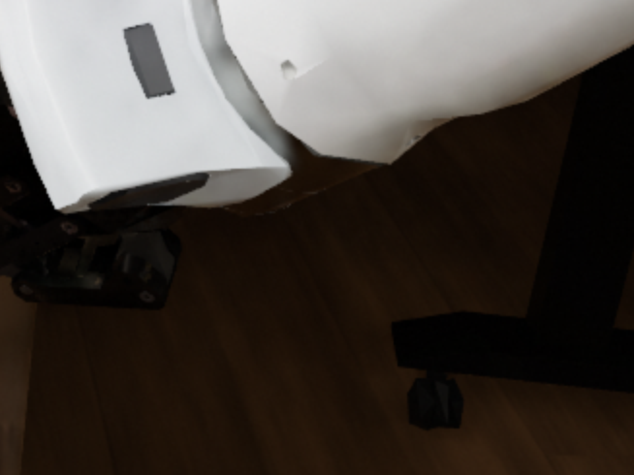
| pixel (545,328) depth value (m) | 1.76 |
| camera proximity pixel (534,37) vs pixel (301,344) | pixel (534,37) |
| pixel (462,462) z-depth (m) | 1.77 |
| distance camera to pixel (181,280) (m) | 2.03 |
